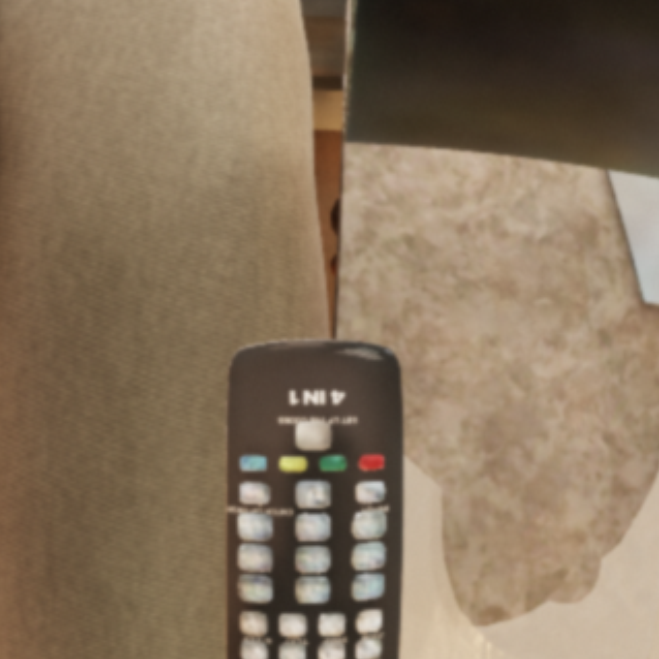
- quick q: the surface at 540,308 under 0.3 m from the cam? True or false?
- False.
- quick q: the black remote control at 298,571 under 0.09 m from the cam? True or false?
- False.
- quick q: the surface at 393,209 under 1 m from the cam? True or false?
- True.
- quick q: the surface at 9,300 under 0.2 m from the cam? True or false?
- False.
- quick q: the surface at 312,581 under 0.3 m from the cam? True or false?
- True.
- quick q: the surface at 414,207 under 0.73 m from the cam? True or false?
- True.
